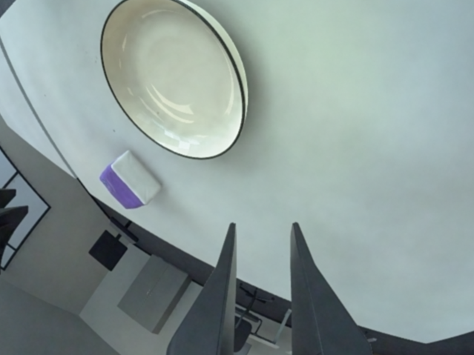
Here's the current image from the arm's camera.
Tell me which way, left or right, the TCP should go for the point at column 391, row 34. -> right
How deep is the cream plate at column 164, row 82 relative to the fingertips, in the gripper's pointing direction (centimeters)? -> 16.5 centimeters
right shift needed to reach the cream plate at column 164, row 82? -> no
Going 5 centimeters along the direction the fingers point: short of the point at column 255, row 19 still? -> yes
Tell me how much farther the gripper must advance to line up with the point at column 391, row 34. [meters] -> 0.067 meters
